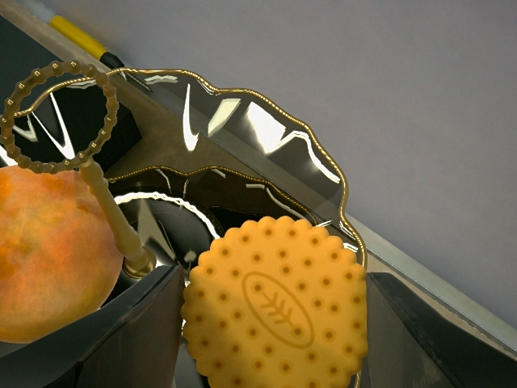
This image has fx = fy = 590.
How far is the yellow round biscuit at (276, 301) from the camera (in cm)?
14.1
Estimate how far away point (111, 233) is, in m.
0.22
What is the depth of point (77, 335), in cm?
9.5
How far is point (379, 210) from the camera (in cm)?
48.2
